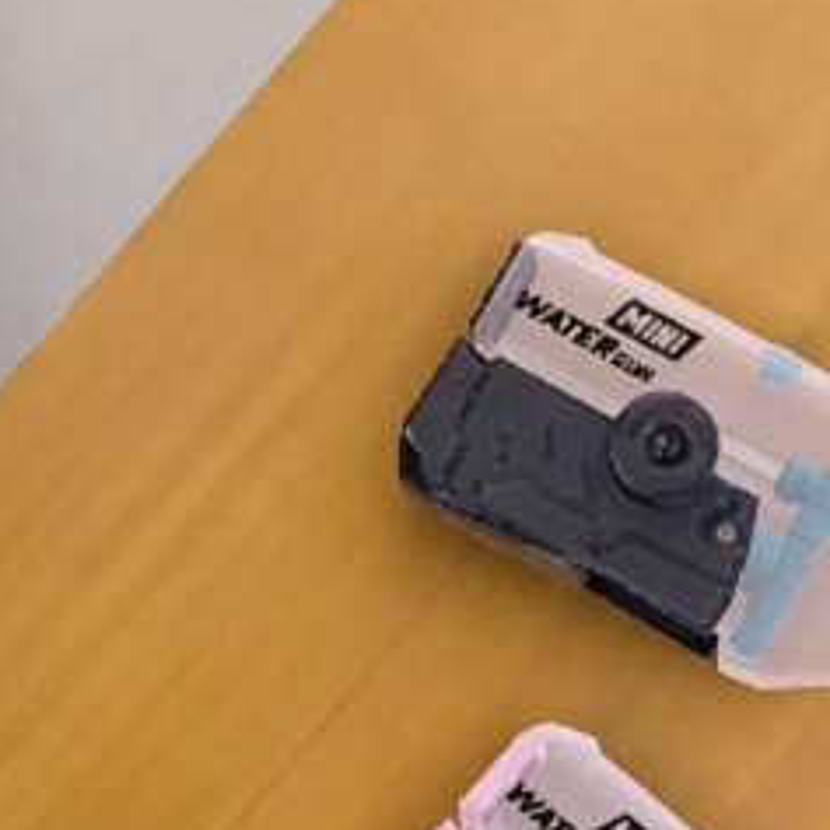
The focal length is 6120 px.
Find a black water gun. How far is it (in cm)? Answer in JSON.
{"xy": [537, 443], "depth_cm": 115.8}
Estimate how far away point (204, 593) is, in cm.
117.9
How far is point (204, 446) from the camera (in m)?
1.186
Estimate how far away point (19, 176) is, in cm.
198.1
